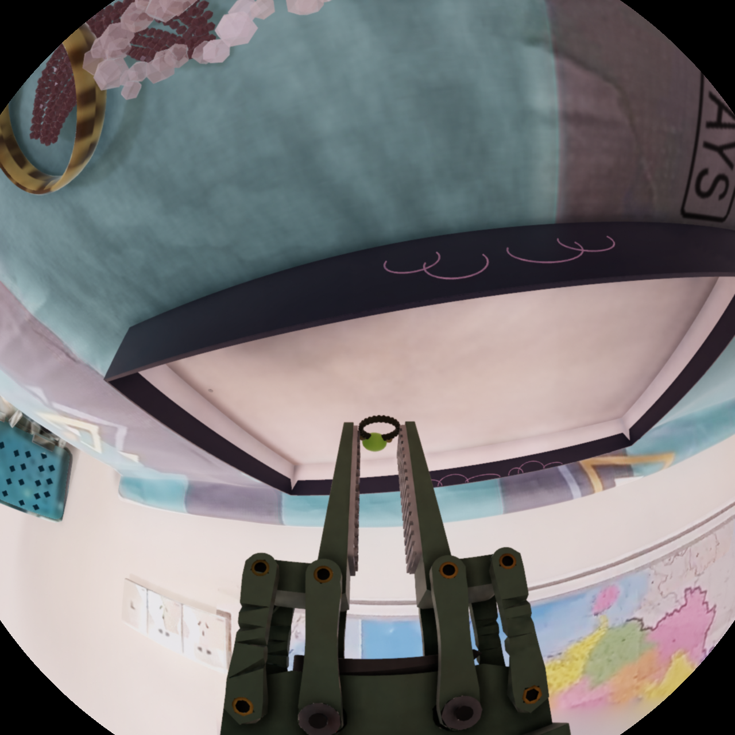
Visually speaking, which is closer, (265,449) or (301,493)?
(265,449)

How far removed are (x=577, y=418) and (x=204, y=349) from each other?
0.25 m

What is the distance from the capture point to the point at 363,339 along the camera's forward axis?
12.7 cm

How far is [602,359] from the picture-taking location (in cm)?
13.8

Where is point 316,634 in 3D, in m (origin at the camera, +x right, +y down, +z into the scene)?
(-0.014, 0.072, 0.060)

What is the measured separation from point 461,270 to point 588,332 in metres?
0.09

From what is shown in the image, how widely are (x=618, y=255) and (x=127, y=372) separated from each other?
0.18 m

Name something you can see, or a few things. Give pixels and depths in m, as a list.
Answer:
- brown mottled bangle [84, 163]: 0.049 m
- shallow open tray [597, 367]: 0.144 m

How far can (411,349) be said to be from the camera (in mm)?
133

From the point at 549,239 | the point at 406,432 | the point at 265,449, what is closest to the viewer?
the point at 549,239

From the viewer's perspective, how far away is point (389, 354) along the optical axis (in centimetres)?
13.5

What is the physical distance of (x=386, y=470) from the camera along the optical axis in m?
0.24

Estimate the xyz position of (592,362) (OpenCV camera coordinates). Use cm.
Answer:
(12.6, -0.3, 14.0)

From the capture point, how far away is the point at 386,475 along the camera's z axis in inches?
9.50

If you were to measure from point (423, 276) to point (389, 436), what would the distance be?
9.4 cm

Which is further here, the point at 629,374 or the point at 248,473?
the point at 248,473

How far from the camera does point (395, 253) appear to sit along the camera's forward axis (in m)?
0.09

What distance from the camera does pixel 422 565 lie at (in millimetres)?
86
